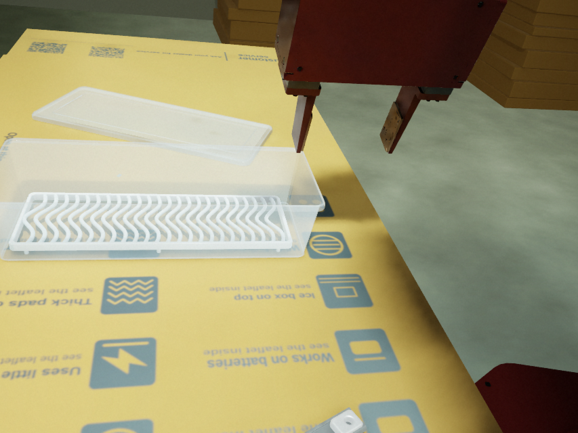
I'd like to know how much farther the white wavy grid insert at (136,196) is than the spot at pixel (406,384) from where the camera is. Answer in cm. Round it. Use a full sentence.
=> Subtracting the depth of the spot at pixel (406,384) from that of the white wavy grid insert at (136,196) gives 15 centimeters.
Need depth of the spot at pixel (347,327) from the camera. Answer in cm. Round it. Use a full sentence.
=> Looking through the camera, the spot at pixel (347,327) is about 45 centimeters away.
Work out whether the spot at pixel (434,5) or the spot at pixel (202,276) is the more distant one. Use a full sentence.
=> Of the spot at pixel (434,5) and the spot at pixel (202,276), the more distant from the viewpoint is the spot at pixel (202,276).
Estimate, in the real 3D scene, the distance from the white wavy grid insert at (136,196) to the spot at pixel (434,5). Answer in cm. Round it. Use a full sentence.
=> The 3D distance between the white wavy grid insert at (136,196) and the spot at pixel (434,5) comes to 34 centimeters.
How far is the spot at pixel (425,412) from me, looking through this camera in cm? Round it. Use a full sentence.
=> The distance between the lens and the spot at pixel (425,412) is 38 centimeters.
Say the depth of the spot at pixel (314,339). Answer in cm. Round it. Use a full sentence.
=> In this image, the depth of the spot at pixel (314,339) is roughly 43 centimeters.
